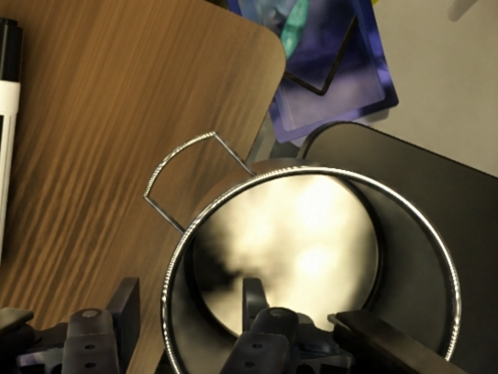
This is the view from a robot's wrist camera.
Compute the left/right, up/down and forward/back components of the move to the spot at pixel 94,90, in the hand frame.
Move the gripper 5.0 cm left, 7.8 cm up and 7.6 cm forward.
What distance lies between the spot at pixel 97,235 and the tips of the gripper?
9.1 cm in a straight line.
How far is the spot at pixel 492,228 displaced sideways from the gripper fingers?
I'd say 13.0 cm right.
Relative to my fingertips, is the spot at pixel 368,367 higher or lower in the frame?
The spot at pixel 368,367 is lower in the frame.
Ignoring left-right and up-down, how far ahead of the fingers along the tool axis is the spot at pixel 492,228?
Estimated 4.5 cm.
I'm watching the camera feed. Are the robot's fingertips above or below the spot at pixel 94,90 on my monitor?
In the image, the robot's fingertips are below the spot at pixel 94,90.
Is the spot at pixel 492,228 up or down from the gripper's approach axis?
For pointing at the spot at pixel 492,228, the required vertical shift in the tool frame is up.
